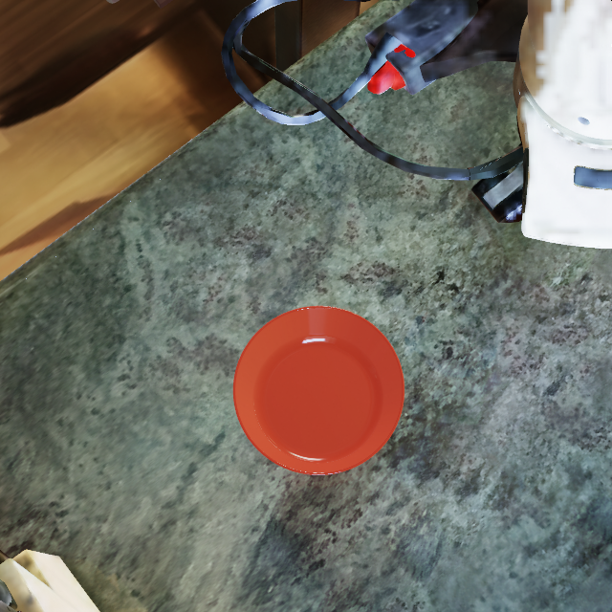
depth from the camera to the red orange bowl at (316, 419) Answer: The depth is 85.1cm.
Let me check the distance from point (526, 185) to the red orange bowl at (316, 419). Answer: Around 32.8cm, point to point.
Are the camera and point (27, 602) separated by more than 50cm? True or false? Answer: true
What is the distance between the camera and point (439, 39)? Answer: 61.0cm from the camera.
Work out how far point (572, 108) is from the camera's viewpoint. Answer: Roughly 53.6cm.
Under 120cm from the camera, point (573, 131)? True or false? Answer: true
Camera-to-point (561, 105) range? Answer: Roughly 54.0cm from the viewpoint.
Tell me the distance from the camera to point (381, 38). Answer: The camera is 62.1cm from point (381, 38).
